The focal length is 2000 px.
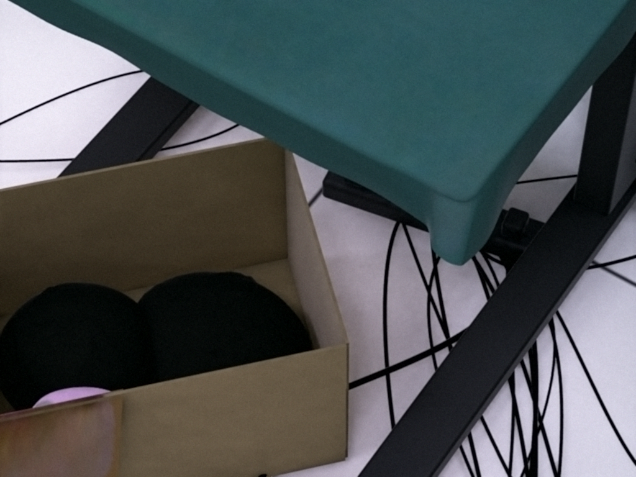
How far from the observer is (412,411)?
2.409 m

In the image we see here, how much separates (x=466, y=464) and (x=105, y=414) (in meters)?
0.473

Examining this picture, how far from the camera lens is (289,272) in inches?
101.44

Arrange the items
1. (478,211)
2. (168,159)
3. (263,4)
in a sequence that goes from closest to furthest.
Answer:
(478,211) < (263,4) < (168,159)

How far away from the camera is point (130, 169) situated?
2361 mm

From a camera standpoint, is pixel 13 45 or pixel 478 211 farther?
pixel 13 45

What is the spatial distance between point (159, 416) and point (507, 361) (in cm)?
46.4

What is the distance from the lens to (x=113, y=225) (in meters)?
2.441

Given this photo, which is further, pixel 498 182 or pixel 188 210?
pixel 188 210

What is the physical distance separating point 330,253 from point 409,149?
83.0cm

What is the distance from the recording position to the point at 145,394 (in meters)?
2.190

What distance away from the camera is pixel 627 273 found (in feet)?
8.457

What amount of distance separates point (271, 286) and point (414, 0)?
0.756 meters

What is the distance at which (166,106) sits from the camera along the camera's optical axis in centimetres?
268.3

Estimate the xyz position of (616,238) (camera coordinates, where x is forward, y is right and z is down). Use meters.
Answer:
(2.610, 0.390, 0.000)

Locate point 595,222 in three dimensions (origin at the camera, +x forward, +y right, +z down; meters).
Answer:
(2.568, 0.357, -0.020)

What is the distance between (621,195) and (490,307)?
9.62 inches

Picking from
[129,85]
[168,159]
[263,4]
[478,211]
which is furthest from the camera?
[129,85]

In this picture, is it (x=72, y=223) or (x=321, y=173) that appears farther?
(x=321, y=173)

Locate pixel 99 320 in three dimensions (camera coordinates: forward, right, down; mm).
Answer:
(2374, -260, 97)

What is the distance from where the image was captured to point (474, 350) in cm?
245.8

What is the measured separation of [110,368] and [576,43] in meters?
0.773

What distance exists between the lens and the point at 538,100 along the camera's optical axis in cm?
180.9
